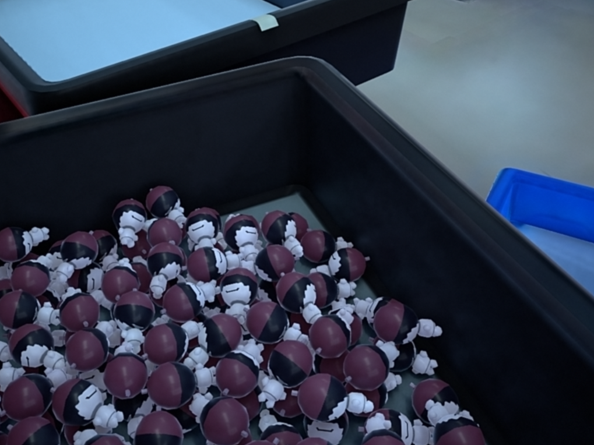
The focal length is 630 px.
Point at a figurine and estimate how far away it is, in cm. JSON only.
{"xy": [213, 267], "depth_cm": 30.7}
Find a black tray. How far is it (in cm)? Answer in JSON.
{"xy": [333, 12], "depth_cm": 43.9}
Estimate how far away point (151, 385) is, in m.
0.253
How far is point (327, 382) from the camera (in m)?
0.246
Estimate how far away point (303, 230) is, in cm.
35.5
